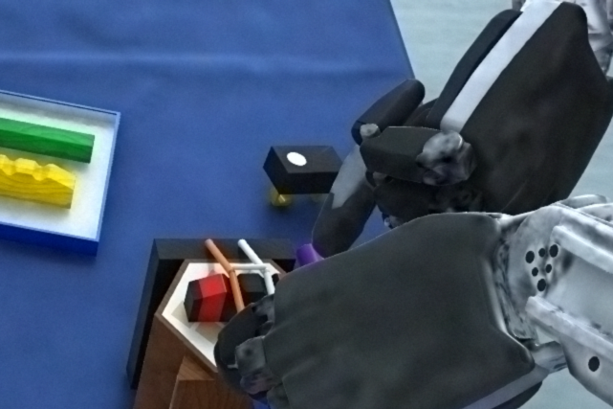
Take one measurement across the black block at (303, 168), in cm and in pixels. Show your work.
True span ≈ 2.8 cm
Edges: (303, 145), (303, 194)
Span in the image = 194 - 145 = 49 px
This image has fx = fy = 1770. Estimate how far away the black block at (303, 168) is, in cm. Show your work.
Depth = focal length × true span / span in the image = 1770 × 2.8 / 49 = 101.1 cm
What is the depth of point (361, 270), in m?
0.62
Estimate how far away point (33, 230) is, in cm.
92.4
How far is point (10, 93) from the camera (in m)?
1.00
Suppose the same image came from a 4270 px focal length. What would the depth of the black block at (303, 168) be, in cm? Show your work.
Depth = focal length × true span / span in the image = 4270 × 2.8 / 49 = 244.0 cm
